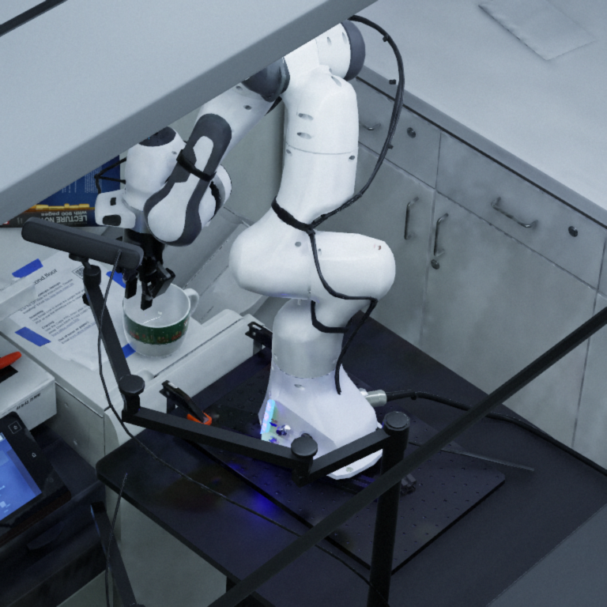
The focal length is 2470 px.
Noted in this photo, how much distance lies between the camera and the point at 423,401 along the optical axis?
4170 mm

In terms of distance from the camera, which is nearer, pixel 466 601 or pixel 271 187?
pixel 466 601

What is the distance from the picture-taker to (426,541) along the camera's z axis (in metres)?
3.917

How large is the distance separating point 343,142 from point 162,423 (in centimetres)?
58.6

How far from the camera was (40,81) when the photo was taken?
2740 mm

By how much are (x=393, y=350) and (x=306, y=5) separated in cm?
147.1

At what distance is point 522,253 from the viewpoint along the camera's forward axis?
5198 millimetres

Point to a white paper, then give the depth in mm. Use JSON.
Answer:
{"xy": [553, 26], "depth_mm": 5406}

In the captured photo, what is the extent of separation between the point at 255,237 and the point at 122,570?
0.556 m

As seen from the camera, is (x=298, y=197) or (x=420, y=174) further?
(x=420, y=174)

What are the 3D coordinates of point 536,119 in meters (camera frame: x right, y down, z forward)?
(0.487, -0.384, 5.162)

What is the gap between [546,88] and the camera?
524.2 cm

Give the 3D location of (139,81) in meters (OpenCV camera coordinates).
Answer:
(-0.182, -0.247, 2.746)

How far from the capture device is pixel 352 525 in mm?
3936

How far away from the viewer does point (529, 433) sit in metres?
4.127

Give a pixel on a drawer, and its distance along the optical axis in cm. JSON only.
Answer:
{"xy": [559, 236], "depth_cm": 509.0}

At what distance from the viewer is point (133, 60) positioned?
2.774 m

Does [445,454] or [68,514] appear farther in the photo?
[68,514]

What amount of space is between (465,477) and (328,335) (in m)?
0.362
